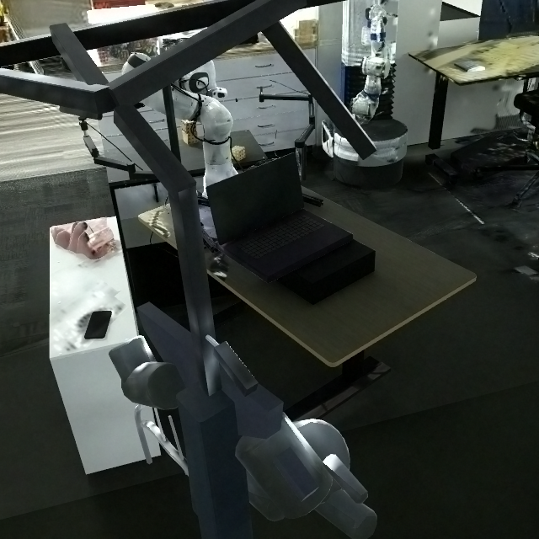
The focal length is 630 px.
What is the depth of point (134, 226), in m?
3.012
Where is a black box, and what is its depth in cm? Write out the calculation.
Pixel: (335, 277)
Endpoints: (294, 292), (375, 250)
Apparent size = √((375 − 294)² + (292 − 250)²) = 91 px
Physical size ≈ 32.2 cm
Depth = focal length × physical size ÷ apparent size = 630 × 32.2 ÷ 91 = 222.9 cm
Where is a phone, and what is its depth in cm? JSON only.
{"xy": [101, 317], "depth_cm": 224.4}
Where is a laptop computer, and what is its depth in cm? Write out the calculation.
Pixel: (276, 221)
Endpoints: (247, 170), (298, 267)
Apparent size = √((298 − 247)² + (267 − 170)²) = 110 px
Physical size ≈ 39.6 cm
Depth = focal length × physical size ÷ apparent size = 630 × 39.6 ÷ 110 = 226.8 cm
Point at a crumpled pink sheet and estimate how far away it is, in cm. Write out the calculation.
Pixel: (84, 237)
Endpoints: (59, 245), (113, 235)
Apparent size = √((113 − 59)² + (245 − 235)²) = 55 px
Physical size ≈ 23.9 cm
Depth = focal length × physical size ÷ apparent size = 630 × 23.9 ÷ 55 = 273.8 cm
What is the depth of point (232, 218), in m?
2.190
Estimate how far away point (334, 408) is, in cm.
257.0
